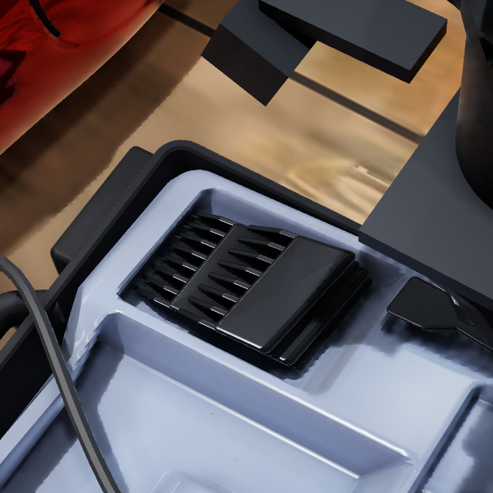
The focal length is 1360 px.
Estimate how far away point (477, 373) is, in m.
0.484
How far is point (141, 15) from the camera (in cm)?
58.2
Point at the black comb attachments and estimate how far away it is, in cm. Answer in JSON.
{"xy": [249, 291], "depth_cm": 50.0}
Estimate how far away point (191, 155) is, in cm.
55.1
